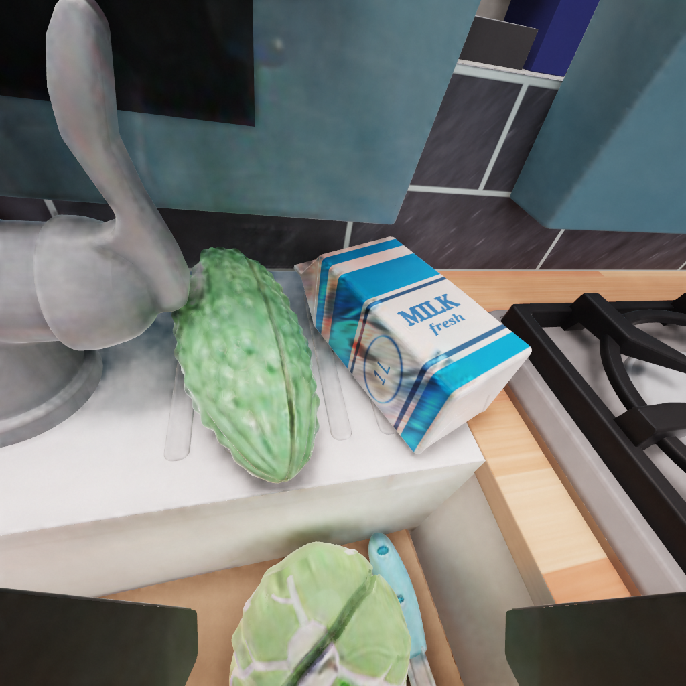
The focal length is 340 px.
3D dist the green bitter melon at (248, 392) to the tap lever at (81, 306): 0.045 meters.
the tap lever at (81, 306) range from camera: 0.083 meters.
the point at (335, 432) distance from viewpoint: 0.122 meters.
